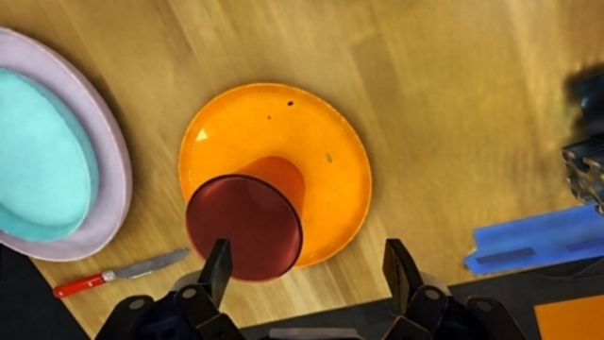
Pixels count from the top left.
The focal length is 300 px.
Compared with the red cup seen at 253,229, is the surface at 179,318 farther from the camera?
No
Compared with the surface at 428,315, is the table knife seen at 165,261 farther from the camera?
Yes
Compared with the surface at 248,236, is the surface at 19,169 farther from the camera?
Yes
What depth would a depth sensor at the camera report for the surface at 11,49? Reply in plain English.
The z-distance from the camera to the surface at 11,49 is 27.6 cm.
what's the real distance the surface at 6,111 to the red cup seen at 253,229
Reply in plain English.
Between the surface at 6,111 and the red cup seen at 253,229, the distance is 28.1 cm.
